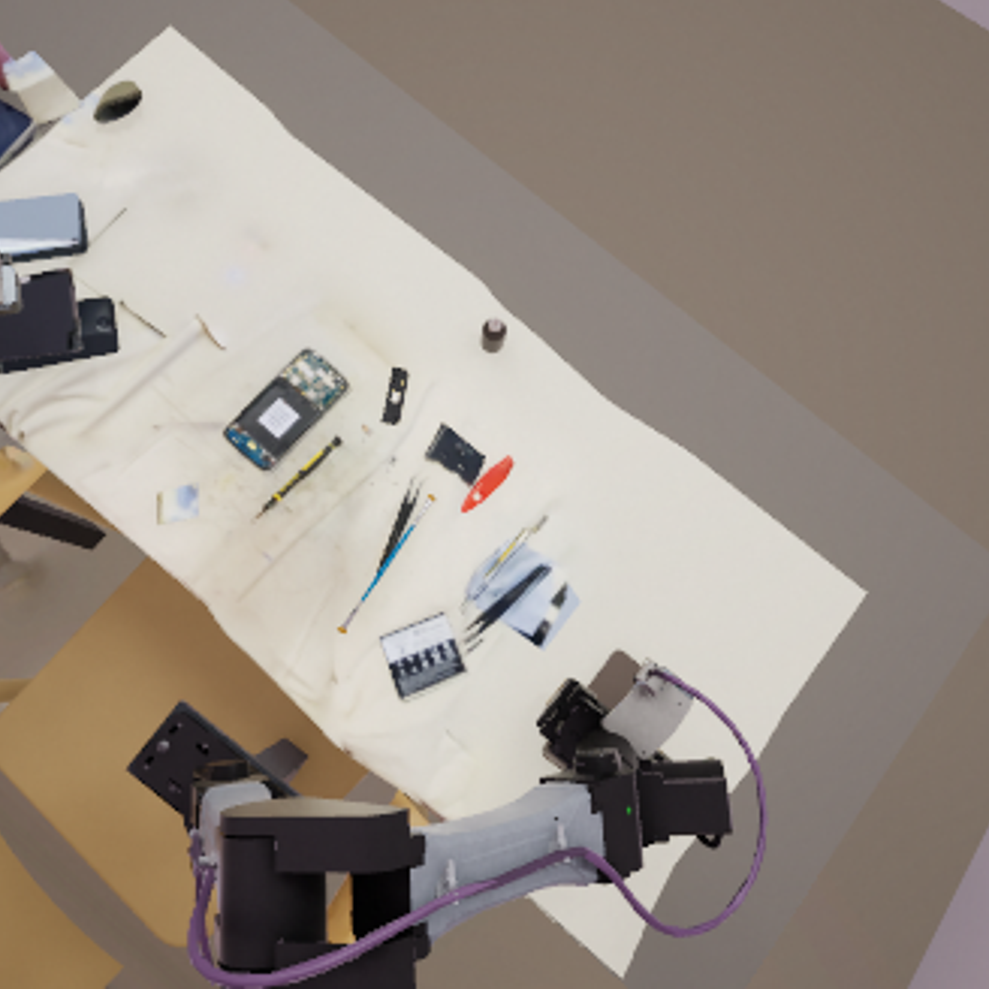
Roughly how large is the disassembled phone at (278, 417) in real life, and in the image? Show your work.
Real span ≈ 13.7 cm
Edge pixels: (244, 455), (328, 363)
Span in pixels = sqrt((328 - 244)^2 + (455 - 363)^2) = 125 px
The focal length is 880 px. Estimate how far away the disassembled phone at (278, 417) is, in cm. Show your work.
Distance = focal length * real span / span in pixels = 880 * 13.7 / 125 = 96.4 cm
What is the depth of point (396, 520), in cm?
95.3
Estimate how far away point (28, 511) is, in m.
1.450
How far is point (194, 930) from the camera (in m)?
0.492
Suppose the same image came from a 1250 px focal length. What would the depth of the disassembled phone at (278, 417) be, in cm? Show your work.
Distance = focal length * real span / span in pixels = 1250 * 13.7 / 125 = 137.0 cm
